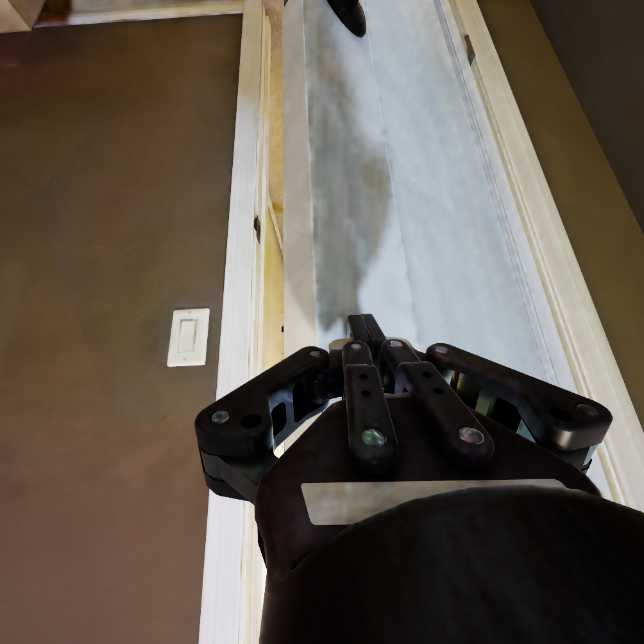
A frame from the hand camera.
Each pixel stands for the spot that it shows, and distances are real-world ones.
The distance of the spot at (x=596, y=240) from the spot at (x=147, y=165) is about 42.1 inches.
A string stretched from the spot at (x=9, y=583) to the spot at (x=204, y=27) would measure 56.7 inches.
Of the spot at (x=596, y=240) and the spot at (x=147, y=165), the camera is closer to the spot at (x=596, y=240).
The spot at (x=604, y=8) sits 27.3 inches from the camera.
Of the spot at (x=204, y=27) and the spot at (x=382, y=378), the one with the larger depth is the spot at (x=204, y=27).
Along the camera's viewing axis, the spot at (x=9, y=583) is 18.0 inches out.
